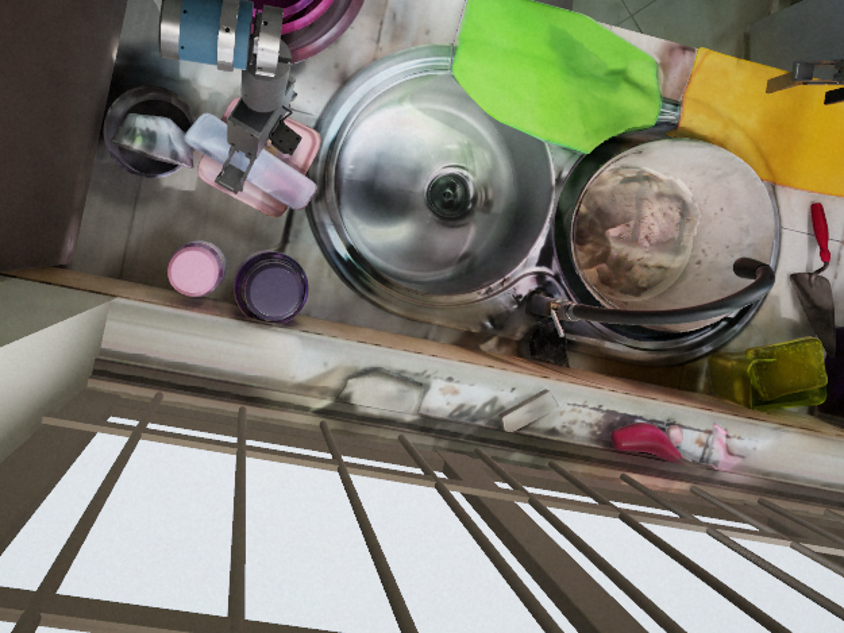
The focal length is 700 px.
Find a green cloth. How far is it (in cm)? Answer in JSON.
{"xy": [589, 92], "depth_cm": 115.7}
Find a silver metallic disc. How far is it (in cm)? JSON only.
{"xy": [404, 151], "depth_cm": 128.4}
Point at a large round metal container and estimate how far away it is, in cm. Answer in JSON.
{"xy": [729, 235], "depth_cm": 122.3}
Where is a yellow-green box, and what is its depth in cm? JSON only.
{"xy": [728, 378], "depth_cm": 114.8}
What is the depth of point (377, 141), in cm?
127.2
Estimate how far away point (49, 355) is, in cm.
58.0
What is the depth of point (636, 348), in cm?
118.2
